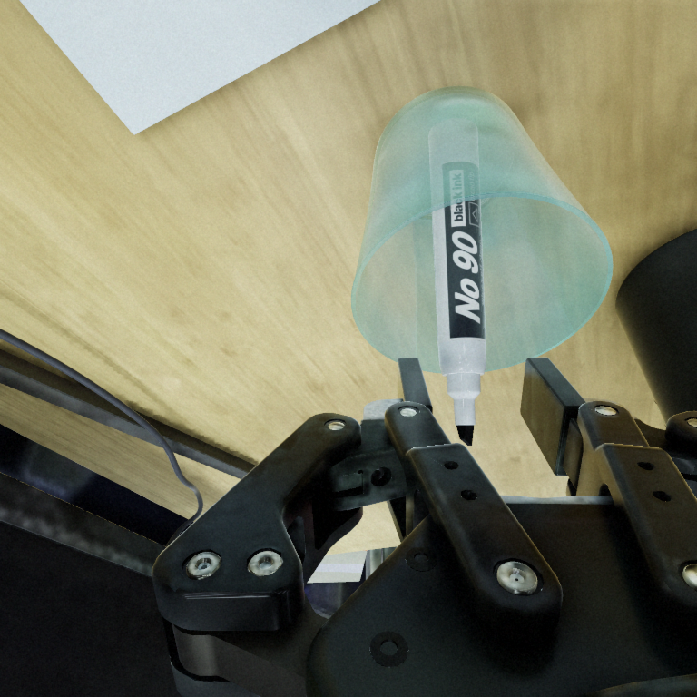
Query: How far does the white marker @ (x=451, y=323) lie from the point of view of this shot?
A: 16.7 centimeters B: 23.5 centimeters
Result: A
Query: Which sits further from the lens, the spot at (x=112, y=664) or the spot at (x=476, y=566)?
A: the spot at (x=112, y=664) B: the spot at (x=476, y=566)
Result: A
Query: How far does the camera sit from the spot at (x=152, y=387)?
A: 34.0 centimeters B: 15.9 centimeters C: 3.5 centimeters D: 7.4 centimeters
Result: A
Query: How far back from the lens is the spot at (x=437, y=542)?
A: 8.4 centimeters B: 29.1 centimeters C: 15.6 centimeters
Result: A
Query: Please compare the spot at (x=574, y=571) and the spot at (x=478, y=279) and say which is nearer to the camera.
A: the spot at (x=574, y=571) B: the spot at (x=478, y=279)
Result: A
